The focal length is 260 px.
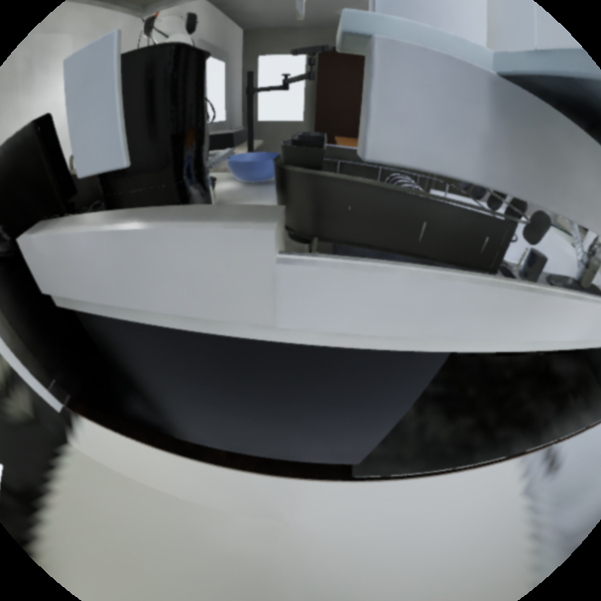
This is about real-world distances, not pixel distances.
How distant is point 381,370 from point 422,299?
0.18 m

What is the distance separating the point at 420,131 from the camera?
0.12 meters

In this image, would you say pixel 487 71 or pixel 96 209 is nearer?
pixel 487 71

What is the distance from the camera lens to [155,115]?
0.813ft

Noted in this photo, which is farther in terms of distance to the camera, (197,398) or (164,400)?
(164,400)

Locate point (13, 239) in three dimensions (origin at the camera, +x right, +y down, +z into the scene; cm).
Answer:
(-73.8, -15.0, 35.4)

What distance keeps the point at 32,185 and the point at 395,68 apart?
1.899ft

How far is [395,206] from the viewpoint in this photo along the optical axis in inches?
9.79

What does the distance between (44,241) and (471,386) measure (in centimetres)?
155.6

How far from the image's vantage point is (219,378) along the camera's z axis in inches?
16.42

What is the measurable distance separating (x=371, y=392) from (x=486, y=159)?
1.221 ft

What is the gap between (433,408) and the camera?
995 millimetres

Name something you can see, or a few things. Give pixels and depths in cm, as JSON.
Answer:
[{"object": "cutlery caddy", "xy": [305, 151], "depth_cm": 22.8}, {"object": "blue bowl", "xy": [262, 166], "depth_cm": 60.4}, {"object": "dish rack", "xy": [383, 210], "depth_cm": 25.4}]

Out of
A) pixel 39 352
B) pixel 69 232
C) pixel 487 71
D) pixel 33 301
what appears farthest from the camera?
pixel 39 352

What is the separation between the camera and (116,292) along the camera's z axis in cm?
25.1

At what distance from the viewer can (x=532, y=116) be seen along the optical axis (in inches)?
3.73

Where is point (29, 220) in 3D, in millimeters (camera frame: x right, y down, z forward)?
(-583, -166, 316)

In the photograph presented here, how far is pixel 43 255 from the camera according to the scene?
0.22 metres
